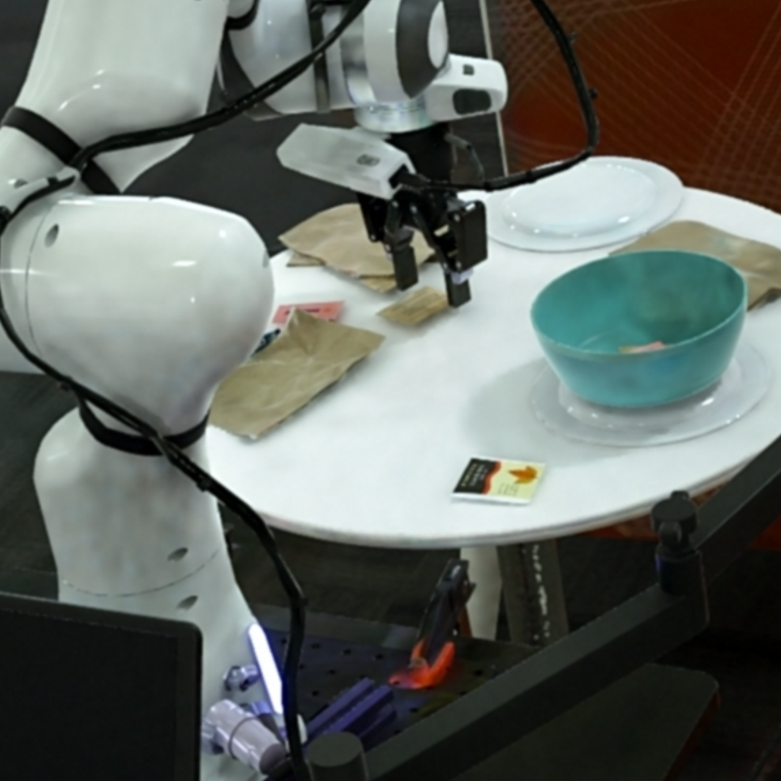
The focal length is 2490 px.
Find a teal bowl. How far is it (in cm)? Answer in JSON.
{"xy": [634, 288], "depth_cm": 207.4}
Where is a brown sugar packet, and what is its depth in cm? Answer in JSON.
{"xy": [412, 311], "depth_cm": 221.0}
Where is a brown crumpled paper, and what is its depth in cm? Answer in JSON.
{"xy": [256, 395], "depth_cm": 215.3}
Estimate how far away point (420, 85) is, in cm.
199.7
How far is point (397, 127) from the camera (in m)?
2.102
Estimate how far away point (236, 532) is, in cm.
341.0
